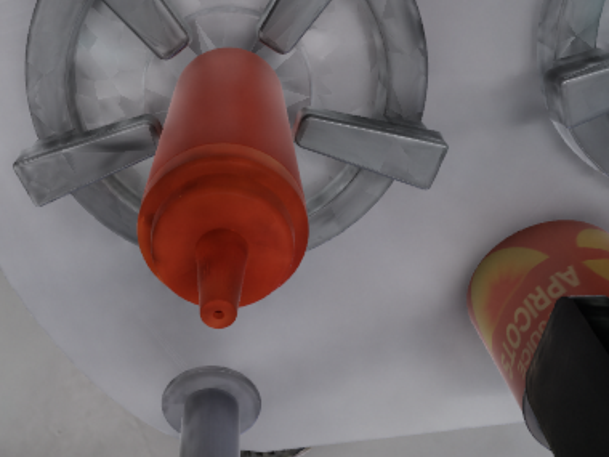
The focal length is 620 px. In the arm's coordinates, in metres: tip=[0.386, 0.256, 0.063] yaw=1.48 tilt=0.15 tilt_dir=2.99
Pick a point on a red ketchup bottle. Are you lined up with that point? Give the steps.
Red ketchup bottle: at (239, 100)
Going straight down, the gripper lands at: (244, 231)
Error right in the picture ≈ 0.000 m
Error up in the picture ≈ 0.013 m
Picture right, in the arm's axes = (cos(yaw), sin(yaw)) = (cos(1.48), sin(1.48)) = (0.091, 0.996)
Picture up, in the arm's axes = (-sin(yaw), cos(yaw)) = (-0.996, 0.091)
Move = error right * picture right + error up * picture up = 0.000 * (0.091, 0.996) + 0.013 * (-0.996, 0.091) = (-0.013, 0.001) m
Target = tip + move = (0.386, 0.256) + (-0.013, 0.001) = (0.373, 0.257) m
Length of the move = sqrt((-0.013)^2 + 0.001^2) = 0.013 m
Lined up (within 0.02 m)? 0.013 < 0.02, so yes
